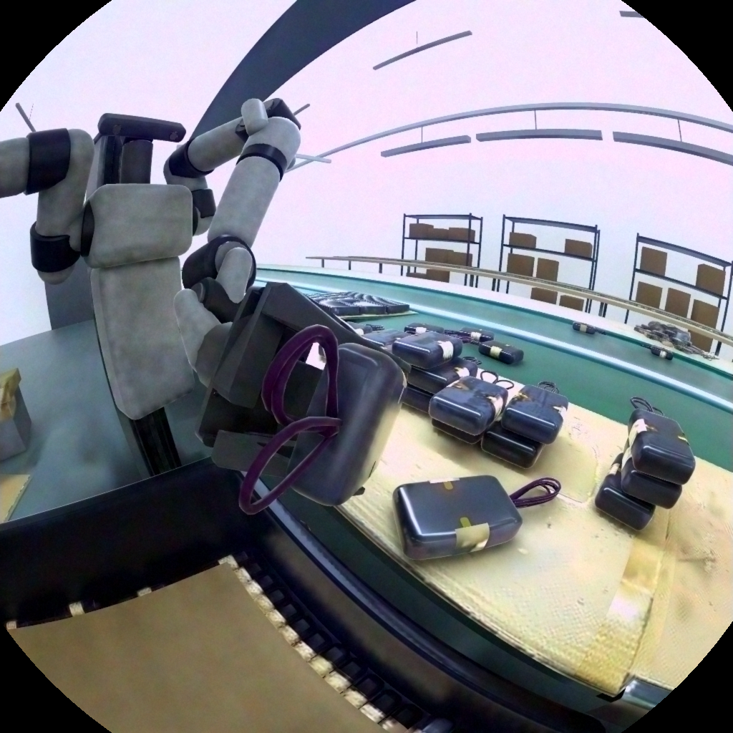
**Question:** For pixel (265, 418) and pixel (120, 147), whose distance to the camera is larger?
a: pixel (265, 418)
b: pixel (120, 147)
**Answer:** b

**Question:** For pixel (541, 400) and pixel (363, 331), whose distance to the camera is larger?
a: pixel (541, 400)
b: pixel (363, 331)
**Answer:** b

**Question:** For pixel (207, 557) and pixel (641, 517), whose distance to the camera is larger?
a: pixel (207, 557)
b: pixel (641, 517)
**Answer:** a

